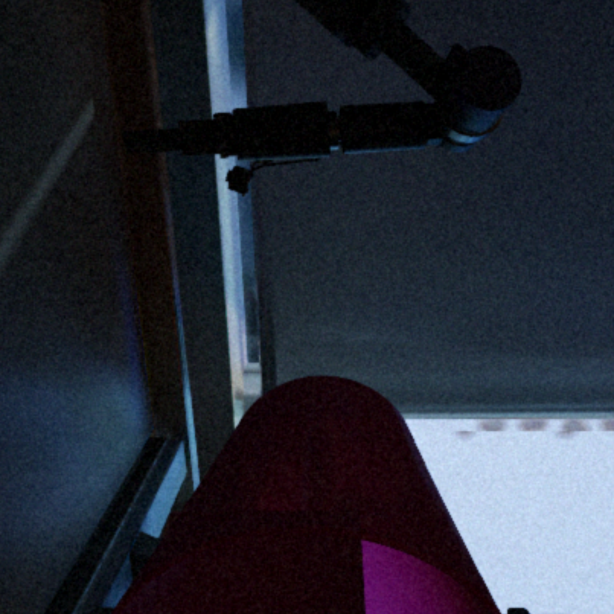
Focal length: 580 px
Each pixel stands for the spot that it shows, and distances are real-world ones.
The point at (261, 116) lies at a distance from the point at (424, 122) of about 6.5 in.
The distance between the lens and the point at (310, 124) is 19.6 in.
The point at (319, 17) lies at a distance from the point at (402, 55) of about 3.5 in.
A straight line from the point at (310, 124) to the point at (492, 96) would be 6.3 in long.
